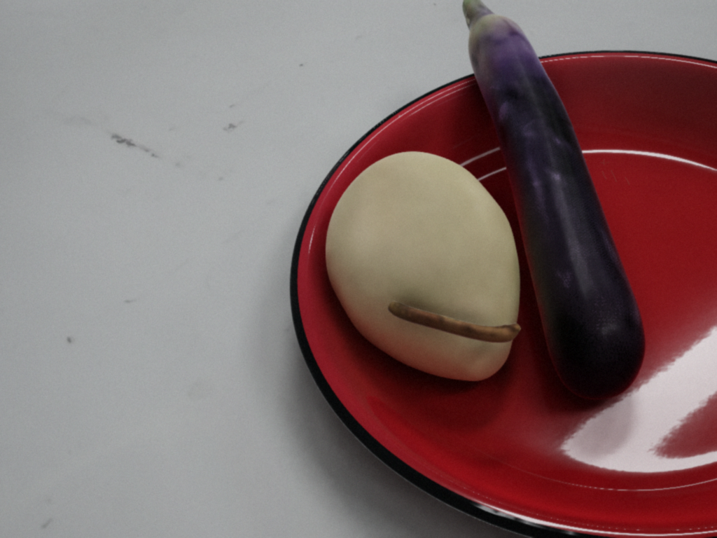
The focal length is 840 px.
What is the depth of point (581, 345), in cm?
28.3
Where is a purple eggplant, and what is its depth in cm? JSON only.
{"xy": [608, 338], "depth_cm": 28.1}
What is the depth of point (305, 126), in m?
0.452
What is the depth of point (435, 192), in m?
0.303
